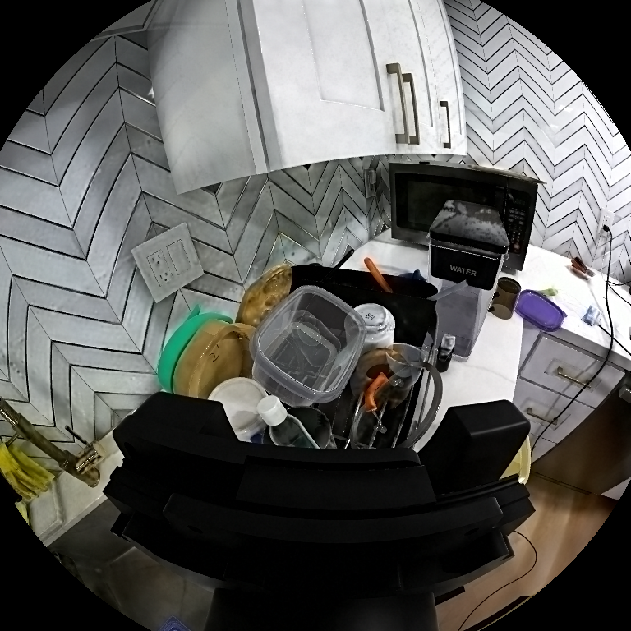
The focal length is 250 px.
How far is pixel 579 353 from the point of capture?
0.411 metres

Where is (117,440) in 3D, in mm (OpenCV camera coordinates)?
(-41, 26, 34)

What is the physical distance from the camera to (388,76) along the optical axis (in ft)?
0.821

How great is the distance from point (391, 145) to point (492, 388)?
471mm

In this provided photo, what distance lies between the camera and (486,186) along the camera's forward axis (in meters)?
0.558

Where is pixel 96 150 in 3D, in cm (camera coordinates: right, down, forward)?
(-37.9, -28.5, 23.1)

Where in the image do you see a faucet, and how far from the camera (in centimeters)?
(85, 469), 25.8 centimeters

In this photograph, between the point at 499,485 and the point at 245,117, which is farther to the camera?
the point at 245,117

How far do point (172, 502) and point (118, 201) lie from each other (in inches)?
19.50

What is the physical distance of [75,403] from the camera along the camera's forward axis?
0.318 m

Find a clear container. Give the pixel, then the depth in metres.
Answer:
(310,351), 0.339 metres

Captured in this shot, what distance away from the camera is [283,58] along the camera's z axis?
0.462 feet

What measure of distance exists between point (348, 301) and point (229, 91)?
36.6 centimetres

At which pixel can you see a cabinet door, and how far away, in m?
[344,71], 0.200 m

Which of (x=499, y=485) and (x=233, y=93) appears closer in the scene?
(x=499, y=485)

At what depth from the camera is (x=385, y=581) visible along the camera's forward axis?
0.018 metres

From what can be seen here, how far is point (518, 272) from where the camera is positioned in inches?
25.94

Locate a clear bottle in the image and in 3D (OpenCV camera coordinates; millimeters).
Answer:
(282, 423), at (-31, 101, 212)

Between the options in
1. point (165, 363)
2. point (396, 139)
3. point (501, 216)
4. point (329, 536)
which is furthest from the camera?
point (501, 216)

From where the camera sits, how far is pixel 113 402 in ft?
1.296

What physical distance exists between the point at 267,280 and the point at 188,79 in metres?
0.338
